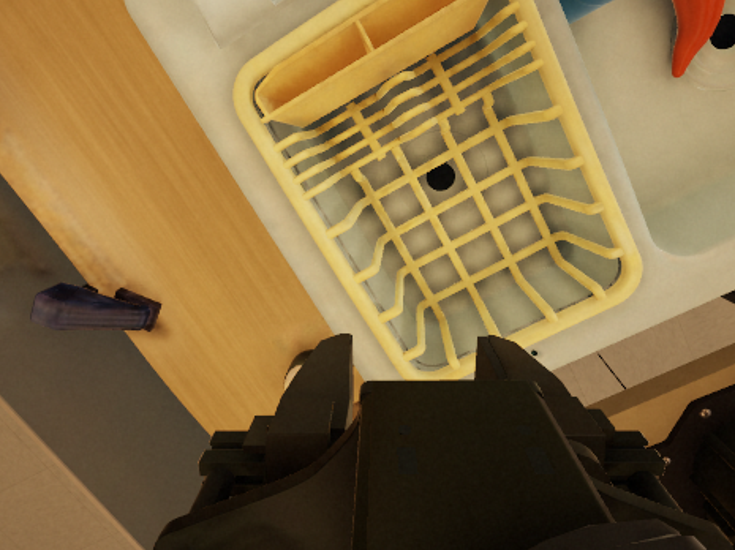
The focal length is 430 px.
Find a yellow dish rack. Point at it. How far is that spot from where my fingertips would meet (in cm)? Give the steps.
Where the fingertips would meet: pixel (414, 366), depth ≈ 13.7 cm
Yellow dish rack: pixel (361, 54), depth ≈ 21.2 cm
Forward = object depth − fingertip depth = 21.2 − 13.7 = 7.5 cm
Right of the fingertips ≈ -2.1 cm
Down from the fingertips ≈ -13.5 cm
Distance = √(forward² + right² + down²) = √(7.5² + (-2.1)² + (-13.5)²) = 15.6 cm
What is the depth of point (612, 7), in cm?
23.1
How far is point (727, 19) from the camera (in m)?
0.251
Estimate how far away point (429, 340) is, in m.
0.261
